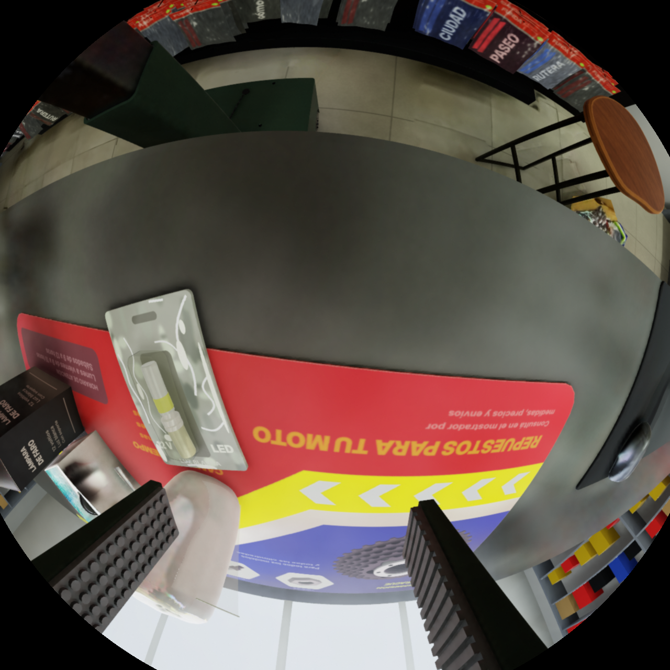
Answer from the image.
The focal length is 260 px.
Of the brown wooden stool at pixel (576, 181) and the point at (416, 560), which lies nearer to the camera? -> Should be the point at (416, 560).
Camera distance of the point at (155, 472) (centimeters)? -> Around 18.0 cm.
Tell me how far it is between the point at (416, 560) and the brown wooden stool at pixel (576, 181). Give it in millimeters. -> Estimated: 945 mm.
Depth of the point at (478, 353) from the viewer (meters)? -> 0.144 m from the camera.
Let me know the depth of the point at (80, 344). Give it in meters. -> Approximately 0.144 m.
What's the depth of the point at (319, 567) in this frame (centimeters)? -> 22.4 cm or so.
